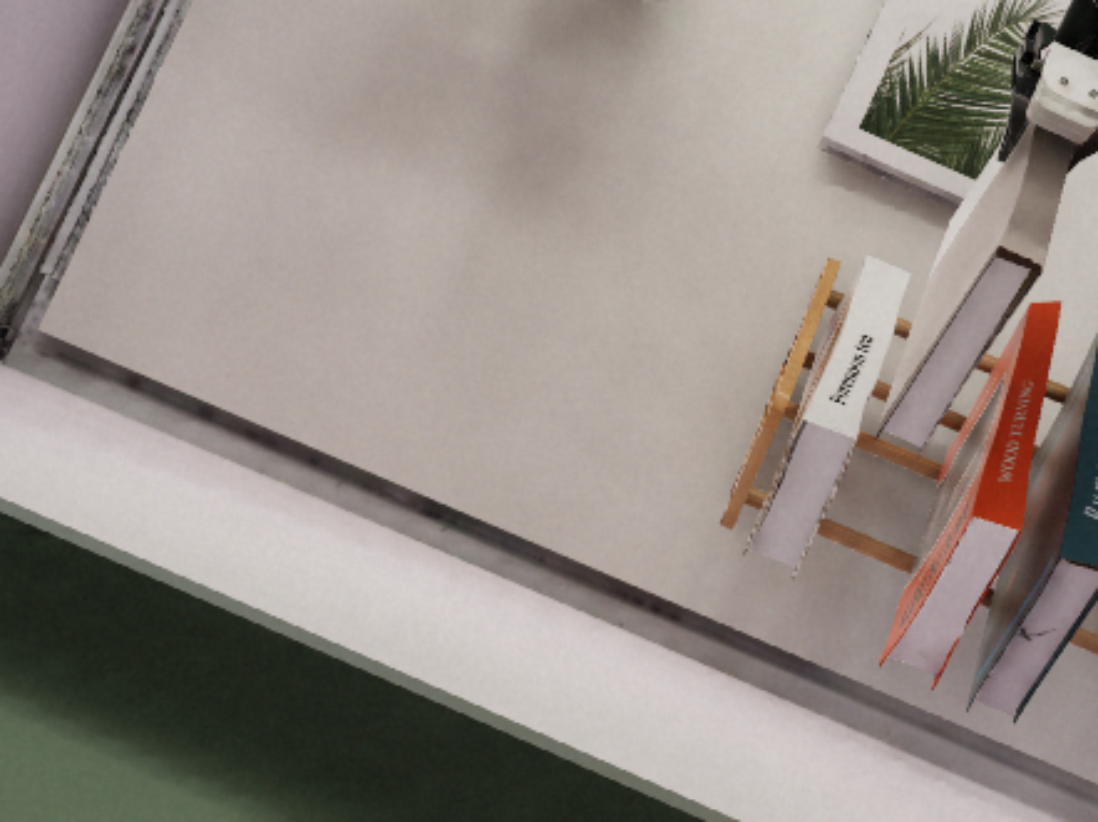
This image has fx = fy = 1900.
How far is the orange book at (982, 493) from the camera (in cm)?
149.6
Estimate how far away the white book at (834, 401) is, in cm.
153.4
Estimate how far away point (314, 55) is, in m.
1.72
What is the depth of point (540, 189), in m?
1.69
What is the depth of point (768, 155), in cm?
169.4
